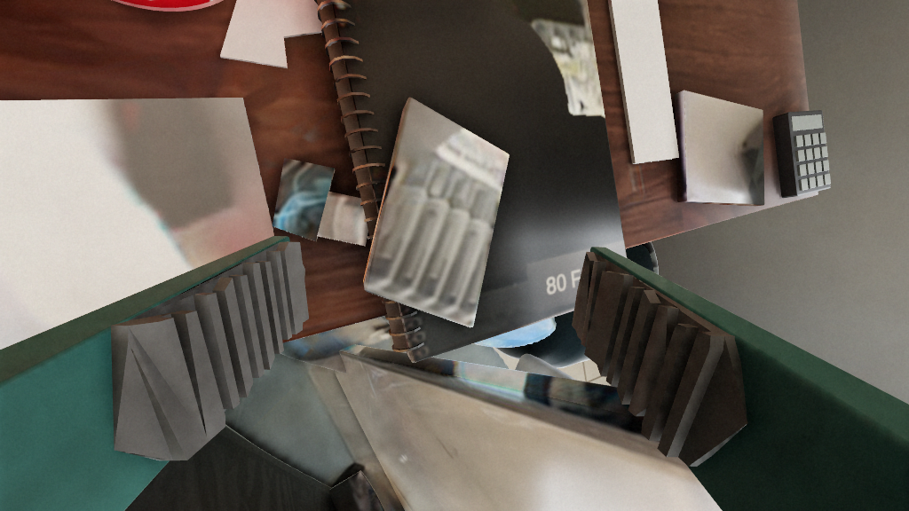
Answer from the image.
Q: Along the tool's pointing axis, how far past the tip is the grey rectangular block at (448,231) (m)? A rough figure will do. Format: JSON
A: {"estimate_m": 0.06}
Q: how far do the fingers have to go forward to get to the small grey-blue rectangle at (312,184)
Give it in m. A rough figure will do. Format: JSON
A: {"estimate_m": 0.08}
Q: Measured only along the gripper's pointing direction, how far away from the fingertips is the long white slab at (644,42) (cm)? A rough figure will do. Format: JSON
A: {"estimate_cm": 20}
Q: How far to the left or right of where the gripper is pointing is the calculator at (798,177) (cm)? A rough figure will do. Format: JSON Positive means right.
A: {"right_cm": 36}
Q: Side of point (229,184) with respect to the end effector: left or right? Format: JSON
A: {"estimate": "left"}
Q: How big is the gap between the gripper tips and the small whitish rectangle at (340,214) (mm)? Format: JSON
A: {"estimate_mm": 89}
